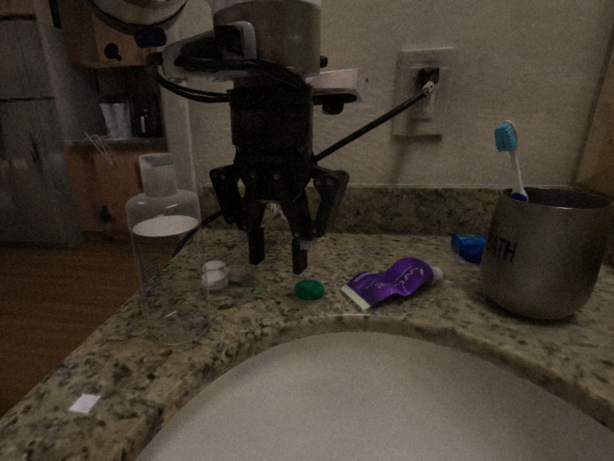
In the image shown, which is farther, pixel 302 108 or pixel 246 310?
pixel 246 310

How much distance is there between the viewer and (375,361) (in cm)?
35.8

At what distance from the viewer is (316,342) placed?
349mm

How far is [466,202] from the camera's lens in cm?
51.8

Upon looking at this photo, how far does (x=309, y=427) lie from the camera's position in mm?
324

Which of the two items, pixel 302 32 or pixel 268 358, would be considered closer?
pixel 302 32

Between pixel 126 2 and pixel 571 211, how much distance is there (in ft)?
1.231

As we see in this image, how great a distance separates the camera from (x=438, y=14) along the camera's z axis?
457 mm

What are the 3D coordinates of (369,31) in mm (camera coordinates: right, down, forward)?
(82, -268, 467)

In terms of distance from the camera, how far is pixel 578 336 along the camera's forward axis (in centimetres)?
31.7

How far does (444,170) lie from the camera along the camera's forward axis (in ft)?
1.719

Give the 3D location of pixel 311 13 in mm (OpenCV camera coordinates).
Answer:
(2, -160, 249)

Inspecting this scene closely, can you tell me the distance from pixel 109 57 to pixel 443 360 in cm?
40.6

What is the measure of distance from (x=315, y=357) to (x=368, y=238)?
0.228 m

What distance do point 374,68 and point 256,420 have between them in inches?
18.11

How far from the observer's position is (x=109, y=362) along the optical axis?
0.257 meters

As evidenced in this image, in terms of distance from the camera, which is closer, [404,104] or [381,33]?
[404,104]
